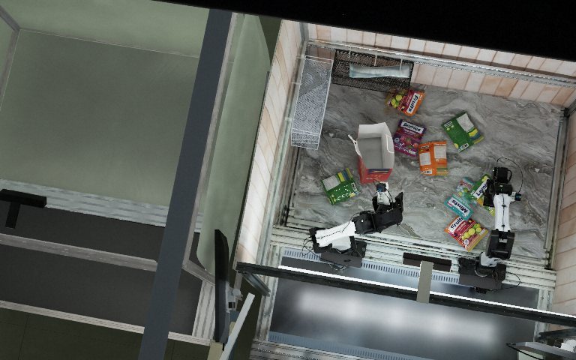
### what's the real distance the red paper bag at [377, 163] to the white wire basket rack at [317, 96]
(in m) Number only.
0.50

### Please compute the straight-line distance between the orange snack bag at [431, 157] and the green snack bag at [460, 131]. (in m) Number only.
0.18

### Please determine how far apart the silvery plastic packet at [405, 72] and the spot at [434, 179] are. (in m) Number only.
0.55

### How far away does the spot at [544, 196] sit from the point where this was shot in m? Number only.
3.93

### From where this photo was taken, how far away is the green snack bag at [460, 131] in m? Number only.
3.98

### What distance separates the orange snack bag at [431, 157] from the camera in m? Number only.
3.96

